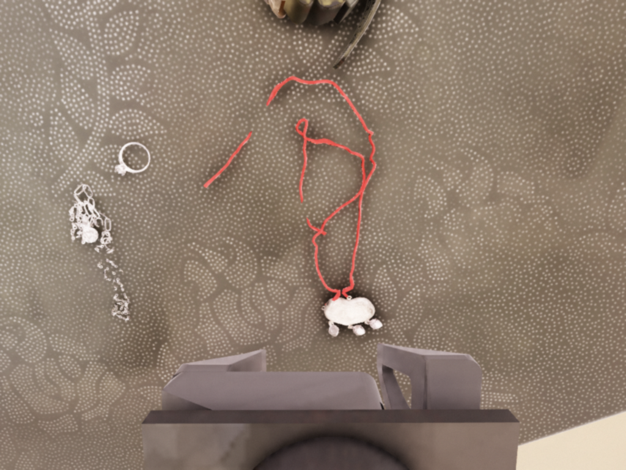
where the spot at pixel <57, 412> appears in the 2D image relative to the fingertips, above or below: below
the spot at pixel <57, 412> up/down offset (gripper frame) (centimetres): 7.8 down
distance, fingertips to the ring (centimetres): 17.3
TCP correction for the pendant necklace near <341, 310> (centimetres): 1.5 right, then 1.0 up
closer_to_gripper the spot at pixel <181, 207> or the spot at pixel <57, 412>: spot at pixel <181, 207>
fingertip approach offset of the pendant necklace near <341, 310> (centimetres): 4.8
